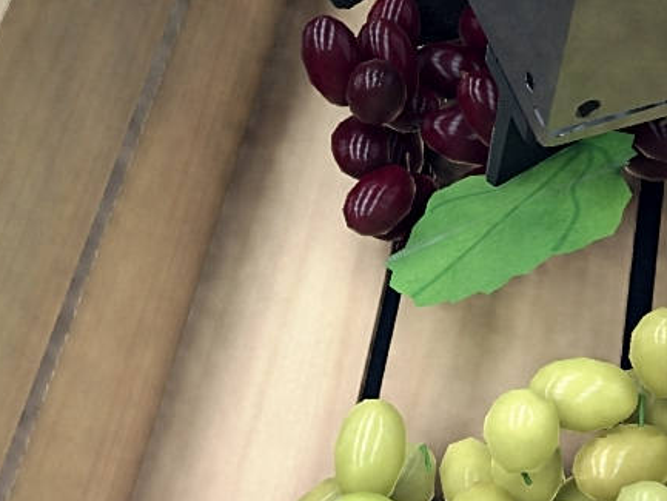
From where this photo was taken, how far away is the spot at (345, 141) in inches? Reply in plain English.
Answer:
The depth of the spot at (345, 141) is 13 inches.
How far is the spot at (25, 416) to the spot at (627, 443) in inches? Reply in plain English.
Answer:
The direct distance between the spot at (25, 416) and the spot at (627, 443) works out to 6 inches.
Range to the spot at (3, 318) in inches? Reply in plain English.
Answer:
Seen from the camera, the spot at (3, 318) lies at a depth of 11 inches.
